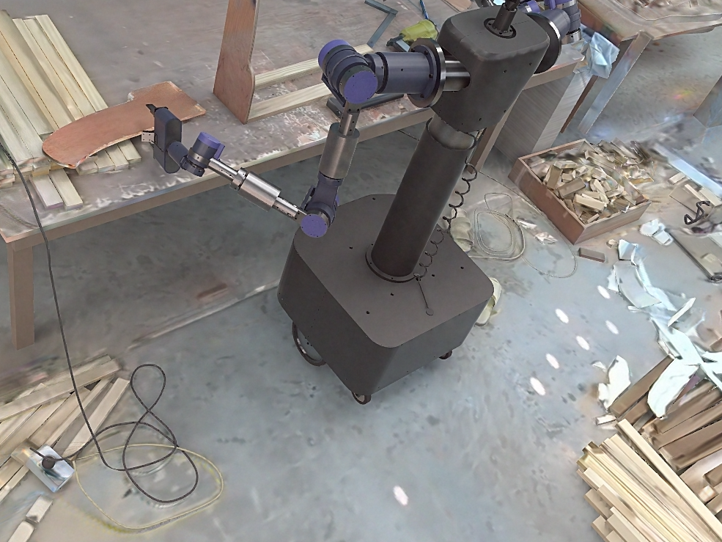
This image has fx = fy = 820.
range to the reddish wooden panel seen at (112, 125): 230cm
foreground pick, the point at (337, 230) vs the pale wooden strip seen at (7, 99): the pale wooden strip seen at (7, 99)
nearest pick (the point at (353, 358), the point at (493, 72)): the point at (493, 72)
